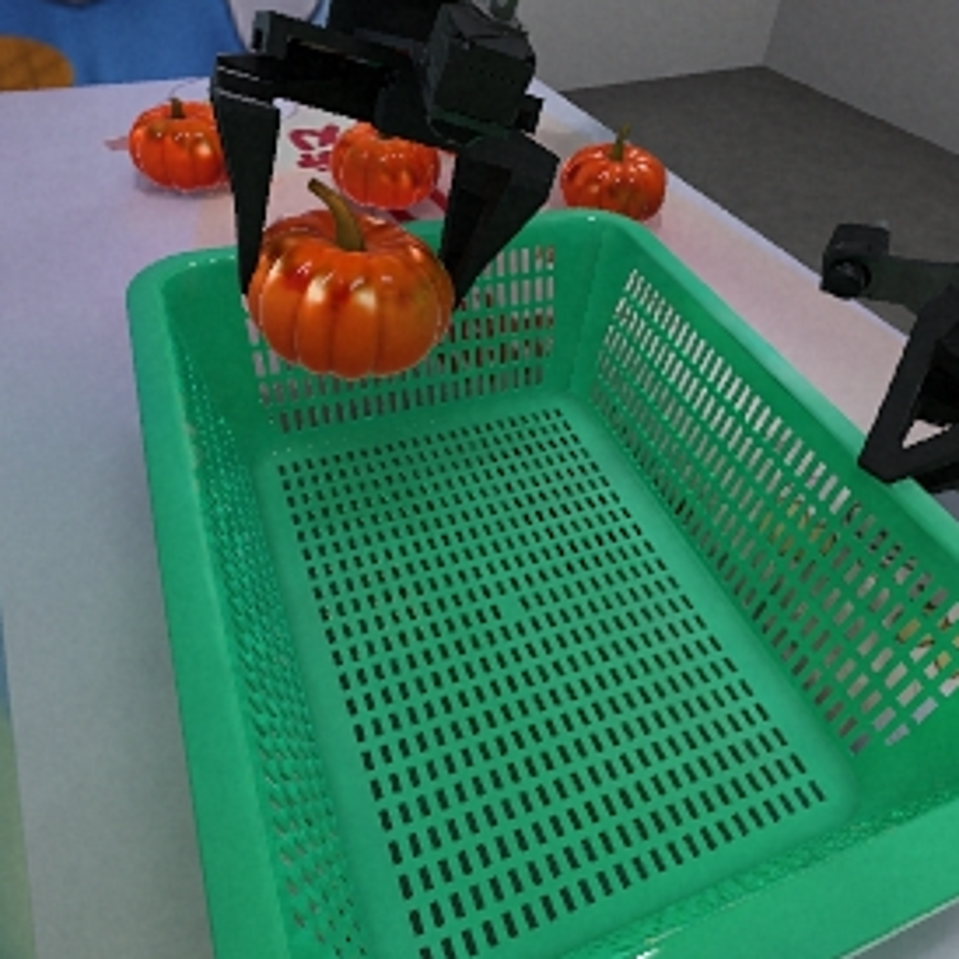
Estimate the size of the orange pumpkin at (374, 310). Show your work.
Actual size: about 7.7 cm
Opposite edges: (262, 248), (437, 345)
Apparent size = sqrt((437 - 262)^2 + (345 - 248)^2) = 200 px
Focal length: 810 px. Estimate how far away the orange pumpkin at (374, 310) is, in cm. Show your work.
Distance from the camera = focal length * actual size / apparent size = 810 * 7.7 / 200 = 31.2 cm
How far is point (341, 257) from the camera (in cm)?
30.6
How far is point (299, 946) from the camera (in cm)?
18.5
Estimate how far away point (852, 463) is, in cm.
31.6
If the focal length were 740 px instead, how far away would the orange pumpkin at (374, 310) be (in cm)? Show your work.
Distance from the camera = focal length * actual size / apparent size = 740 * 7.7 / 200 = 28.5 cm
